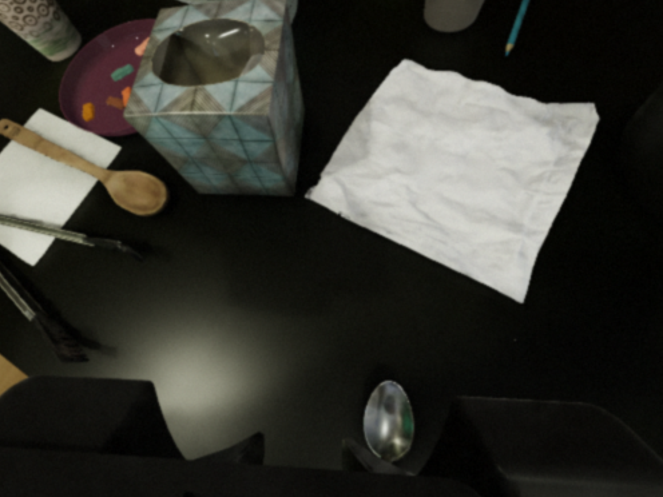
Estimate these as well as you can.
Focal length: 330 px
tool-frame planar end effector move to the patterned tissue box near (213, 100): Left by 0.067 m, up by 0.144 m.
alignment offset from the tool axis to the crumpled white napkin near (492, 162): Right by 0.172 m, up by 0.094 m.
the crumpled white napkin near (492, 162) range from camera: 0.309 m.
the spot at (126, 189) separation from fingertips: 0.323 m.
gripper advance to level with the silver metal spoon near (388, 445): 0.089 m.
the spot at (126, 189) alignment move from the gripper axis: Left by 0.205 m, up by 0.059 m.
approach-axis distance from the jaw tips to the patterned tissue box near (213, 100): 0.131 m.
